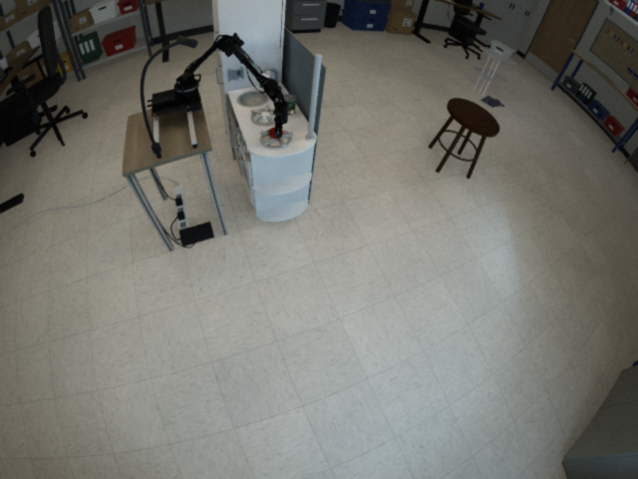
Q: Give the depth of the spot at column 306, row 72 relative to the camera. Answer in m. Answer in a sentence.
A: That's 1.136 meters.
Q: What's the depth to the spot at column 144, row 207 (m)? Tell me briefly.
A: Roughly 1.075 meters from the viewpoint.
Q: Tell me how far into the scene the spot at column 256, row 187 sits, measured from the camera. Answer in m. Answer in a sentence.
A: That's 1.326 meters.
Q: What is the Euclidean distance between the spot at column 279, row 140 and the spot at column 306, row 72 (m)? Tell me briefly.
A: About 0.338 meters apart.
